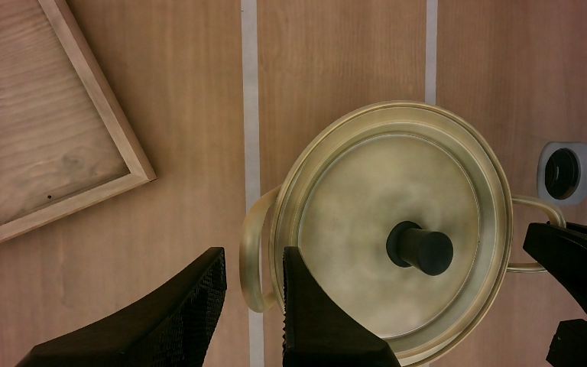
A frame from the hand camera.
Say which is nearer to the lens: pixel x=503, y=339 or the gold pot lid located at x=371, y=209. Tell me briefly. The gold pot lid located at x=371, y=209 is closer.
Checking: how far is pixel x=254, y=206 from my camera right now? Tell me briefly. Somewhere near 129 mm.
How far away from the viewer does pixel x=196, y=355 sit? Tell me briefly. Around 87 mm.
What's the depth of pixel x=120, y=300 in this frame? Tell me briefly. I'd estimate 195 mm.
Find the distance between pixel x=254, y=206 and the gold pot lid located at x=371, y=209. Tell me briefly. Roughly 69 mm.
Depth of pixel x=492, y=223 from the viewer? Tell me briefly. 184 mm from the camera.
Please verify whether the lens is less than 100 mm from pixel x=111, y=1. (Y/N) N.
